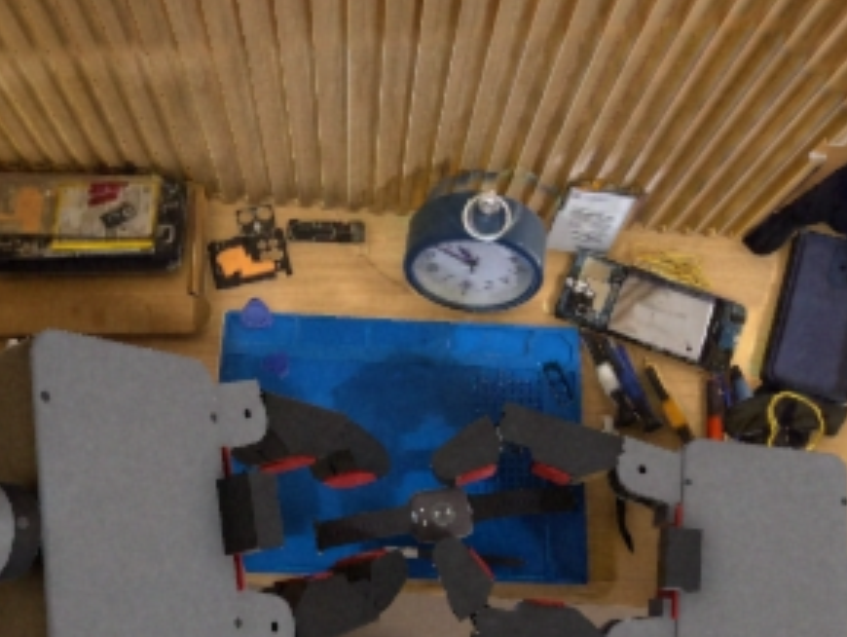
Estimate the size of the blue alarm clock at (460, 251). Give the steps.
Physical size ≈ 11.1 cm
Edges: (405, 251), (545, 251)
Apparent size = 545 - 405 = 140 px
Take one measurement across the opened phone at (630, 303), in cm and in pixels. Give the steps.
Physical size ≈ 16.5 cm
Edges: (564, 280), (738, 341)
Apparent size = √((738 - 564)² + (341 - 280)²) = 184 px
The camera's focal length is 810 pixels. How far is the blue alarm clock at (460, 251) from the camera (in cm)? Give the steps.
Depth = focal length × physical size / apparent size = 810 × 11.1 / 140 = 64.2 cm
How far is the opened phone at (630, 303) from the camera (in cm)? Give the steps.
Depth = focal length × physical size / apparent size = 810 × 16.5 / 184 = 72.6 cm
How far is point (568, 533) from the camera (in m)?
0.688
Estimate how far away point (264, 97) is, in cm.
60.0
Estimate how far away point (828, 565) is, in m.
0.549
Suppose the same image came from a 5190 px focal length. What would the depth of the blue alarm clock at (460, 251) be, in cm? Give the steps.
Depth = focal length × physical size / apparent size = 5190 × 11.1 / 140 = 411.5 cm
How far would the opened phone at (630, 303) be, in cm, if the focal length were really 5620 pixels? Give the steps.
Depth = focal length × physical size / apparent size = 5620 × 16.5 / 184 = 504.0 cm
